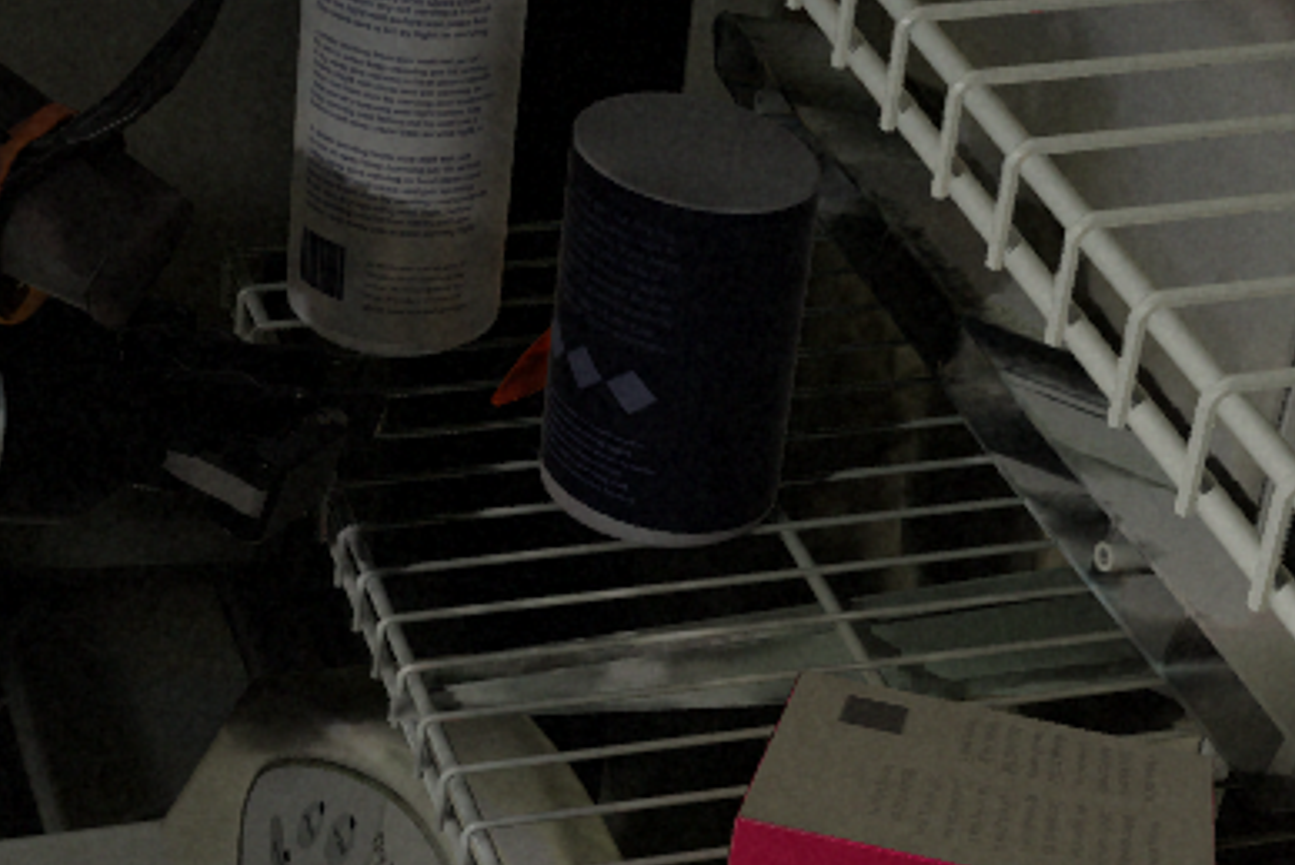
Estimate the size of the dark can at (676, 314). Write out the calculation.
Real size ≈ 15.1 cm
Opposite edges: (648, 543), (704, 97)
Apparent size = √((704 − 648)² + (543 − 97)²) = 450 px
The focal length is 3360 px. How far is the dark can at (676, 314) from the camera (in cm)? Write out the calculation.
Distance = focal length × real size ÷ apparent size = 3360 × 15.1 ÷ 450 = 112.7 cm
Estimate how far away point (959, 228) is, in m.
1.268
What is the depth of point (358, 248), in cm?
119.5
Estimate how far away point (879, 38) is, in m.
1.474
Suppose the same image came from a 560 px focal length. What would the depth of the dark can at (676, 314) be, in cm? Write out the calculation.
Distance = focal length × real size ÷ apparent size = 560 × 15.1 ÷ 450 = 18.8 cm
